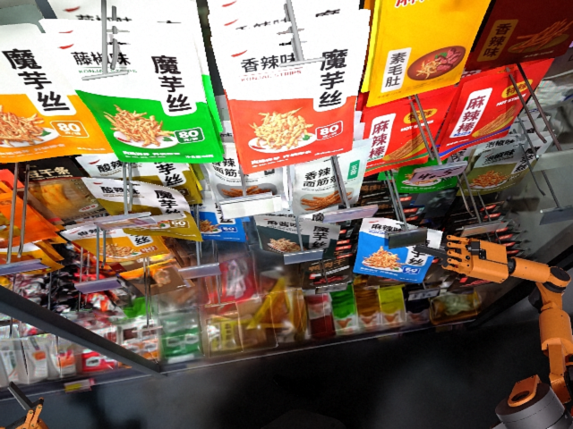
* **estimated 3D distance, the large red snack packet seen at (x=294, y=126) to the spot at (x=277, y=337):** 1.312 metres.
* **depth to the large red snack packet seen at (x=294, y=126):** 0.731 metres.
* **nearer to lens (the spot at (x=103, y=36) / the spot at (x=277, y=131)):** The spot at (x=103, y=36).
